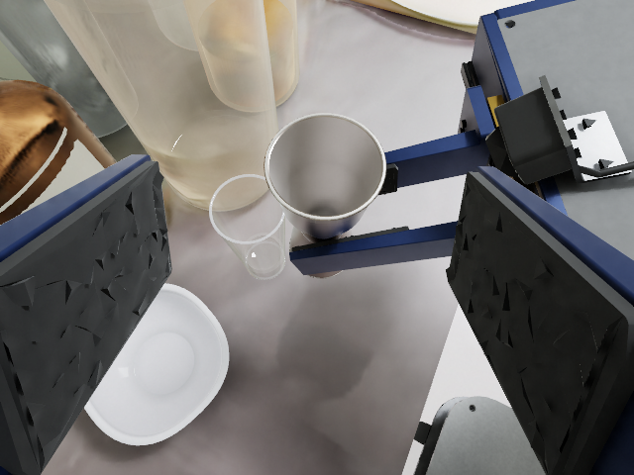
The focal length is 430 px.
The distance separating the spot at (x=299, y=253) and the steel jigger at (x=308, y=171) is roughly 3.5 cm.
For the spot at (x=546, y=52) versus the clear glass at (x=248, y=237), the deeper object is the clear glass at (x=248, y=237).
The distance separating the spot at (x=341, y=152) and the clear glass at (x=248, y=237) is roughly 18.5 cm.
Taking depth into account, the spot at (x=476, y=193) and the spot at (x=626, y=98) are 13.6 cm apart.
